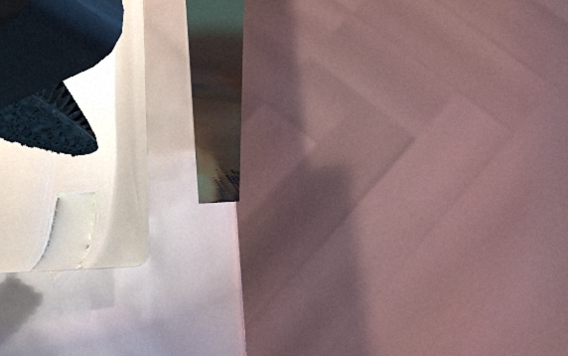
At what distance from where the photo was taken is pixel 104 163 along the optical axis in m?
1.347

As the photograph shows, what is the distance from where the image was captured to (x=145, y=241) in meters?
1.260

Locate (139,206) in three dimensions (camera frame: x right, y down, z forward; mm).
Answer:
(-159, 31, 1303)

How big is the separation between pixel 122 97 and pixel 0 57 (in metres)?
1.168

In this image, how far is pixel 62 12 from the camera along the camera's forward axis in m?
0.213

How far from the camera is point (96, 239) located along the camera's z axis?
4.221 feet

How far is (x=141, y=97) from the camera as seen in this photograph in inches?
52.23

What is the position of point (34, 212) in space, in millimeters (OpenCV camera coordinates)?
(-277, 38, 1309)

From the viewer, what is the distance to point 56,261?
1257 mm

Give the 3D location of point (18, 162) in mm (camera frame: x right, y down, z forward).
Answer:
(-304, -18, 1346)

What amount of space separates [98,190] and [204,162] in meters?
0.476

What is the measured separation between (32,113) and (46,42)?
0.624 ft

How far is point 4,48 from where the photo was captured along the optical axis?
21.5cm

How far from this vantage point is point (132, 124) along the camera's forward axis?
1354mm

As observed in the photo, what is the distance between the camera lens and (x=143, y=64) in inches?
52.18

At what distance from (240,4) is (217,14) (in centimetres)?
1.6
